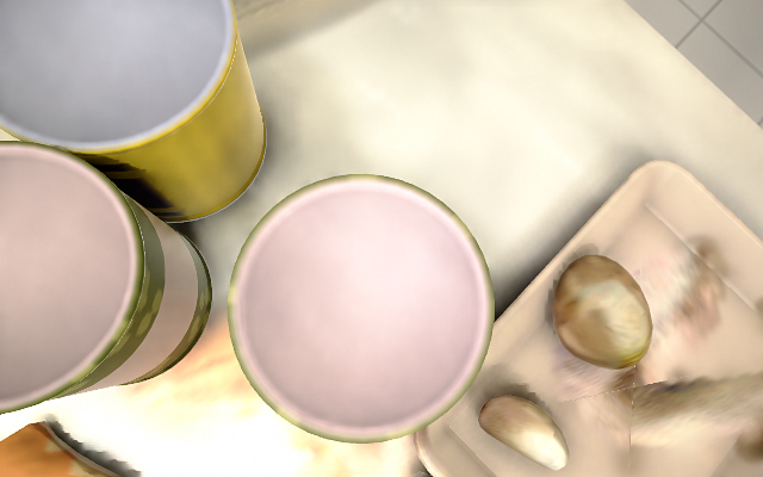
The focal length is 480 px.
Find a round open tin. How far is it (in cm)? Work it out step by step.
Location: (383, 355)
Opposite edges: (361, 174), (361, 443)
Size in the image = 443 - 174 = 269 px
True size ≈ 6.3 cm
Depth = focal length · true size / size in the image = 480 · 6.3 / 269 = 11.2 cm
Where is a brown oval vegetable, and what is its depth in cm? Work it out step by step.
Location: (614, 313)
Opposite edges: (602, 255), (602, 368)
Size in the image = 368 - 255 = 113 px
True size ≈ 4.8 cm
Depth = focal length · true size / size in the image = 480 · 4.8 / 113 = 20.4 cm
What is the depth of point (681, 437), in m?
0.214
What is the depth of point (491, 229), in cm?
22.8
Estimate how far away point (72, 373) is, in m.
0.118
